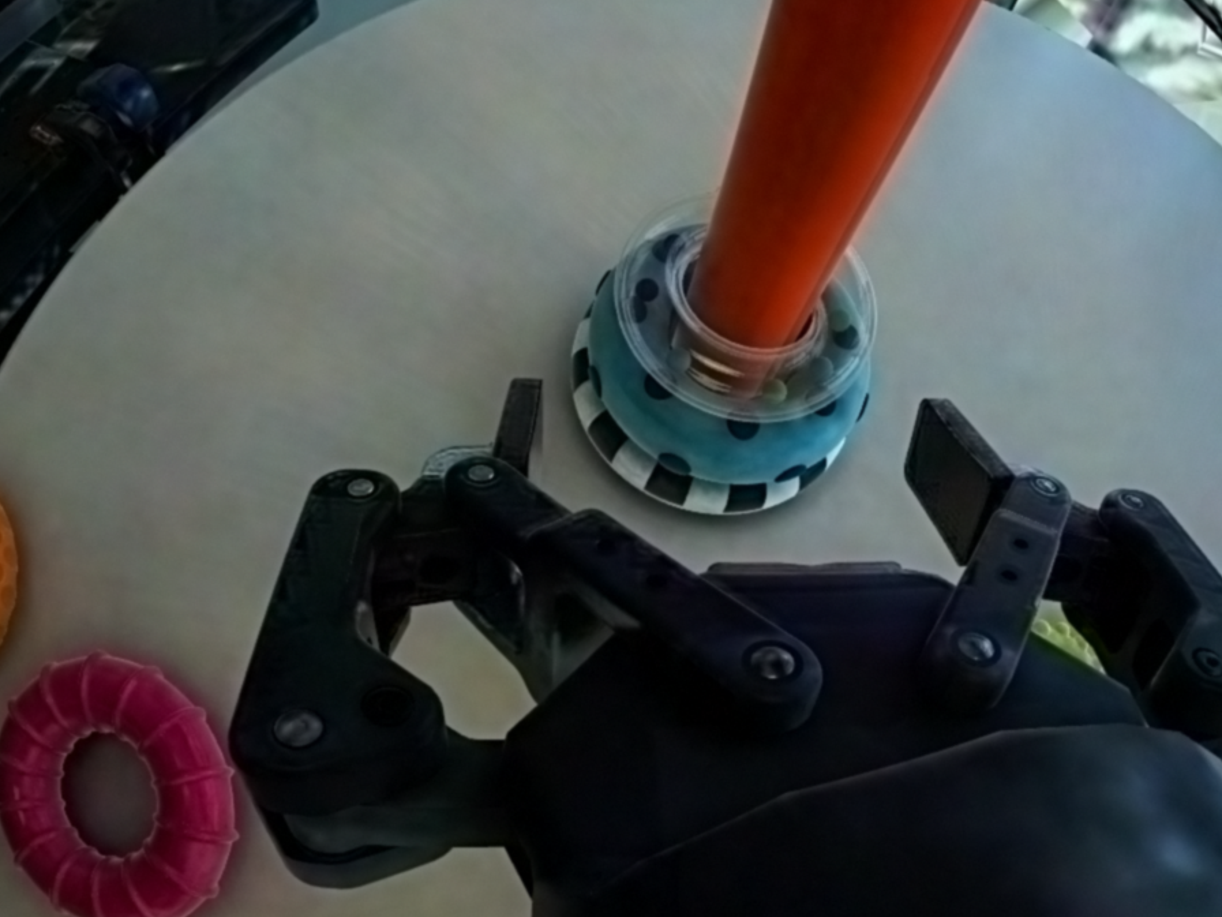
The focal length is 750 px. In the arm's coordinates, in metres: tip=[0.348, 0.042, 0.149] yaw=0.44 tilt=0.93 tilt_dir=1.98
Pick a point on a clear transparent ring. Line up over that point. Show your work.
Clear transparent ring: at (817, 378)
Going straight down, the gripper lands at: (665, 518)
Error right in the picture ≈ 0.032 m
Error up in the picture ≈ 0.019 m
Picture right, in the arm's axes = (cos(yaw), sin(yaw)) = (cos(0.44), sin(0.44)) = (0.905, 0.426)
Picture up, in the arm's axes = (-sin(yaw), cos(yaw)) = (-0.426, 0.905)
Move = error right × picture right + error up × picture up = 0.032 × (0.905, 0.426) + 0.019 × (-0.426, 0.905) = (0.021, 0.031) m
Goal = tip + move = (0.348, 0.042) + (0.021, 0.031) = (0.369, 0.073) m
Length of the move = √(0.021² + 0.031²) = 0.037 m
Lined up already (within 0.02 m)? 0.037 ≥ 0.02, so no
